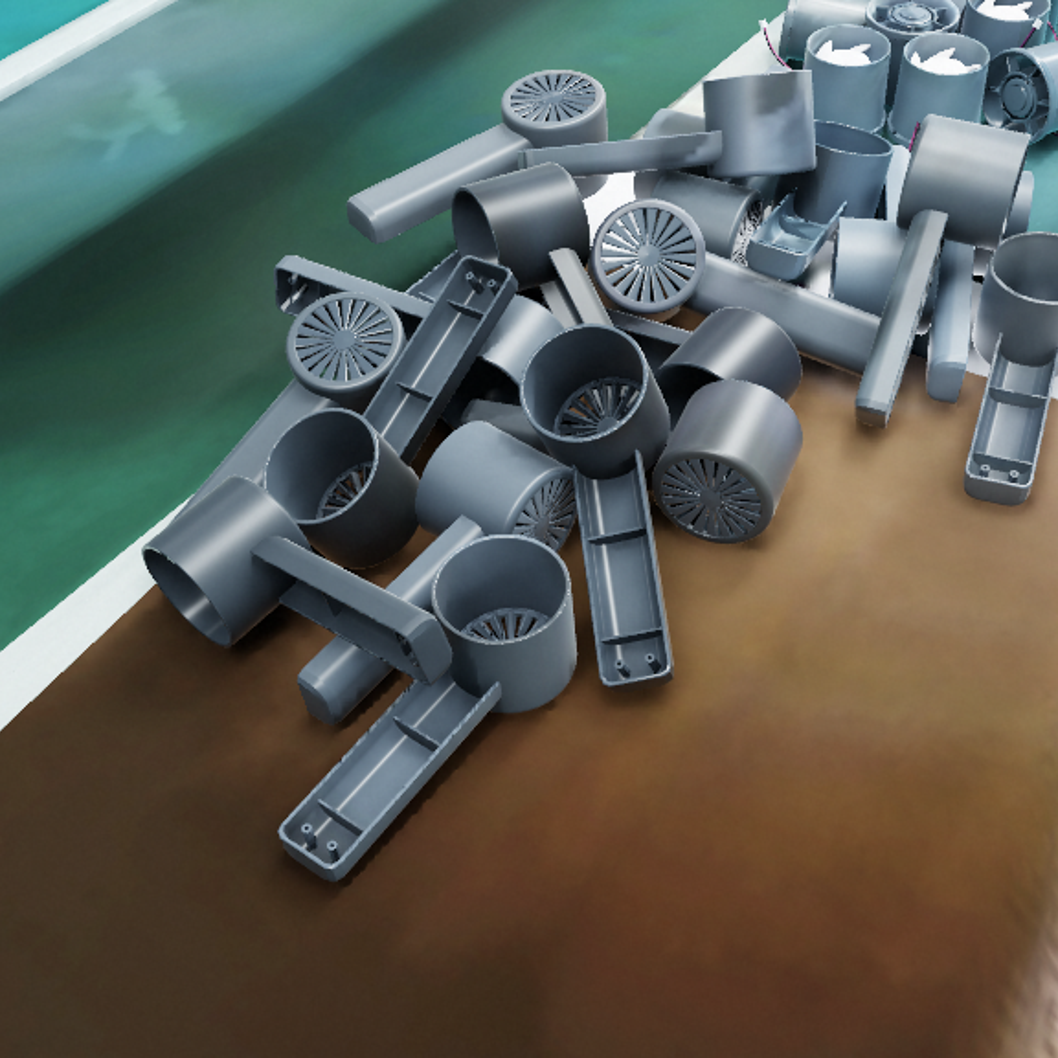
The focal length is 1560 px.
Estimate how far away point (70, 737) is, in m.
0.701
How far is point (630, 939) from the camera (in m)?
0.620
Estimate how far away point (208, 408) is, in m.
0.873
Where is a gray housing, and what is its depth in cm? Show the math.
Position in the image: (412, 744)
Endpoints: (361, 857), (550, 548)
Apparent size = √((550 - 361)² + (857 - 548)²) = 362 px
Real size ≈ 15.8 cm
Distance = focal length × real size / apparent size = 1560 × 15.8 / 362 = 68.1 cm
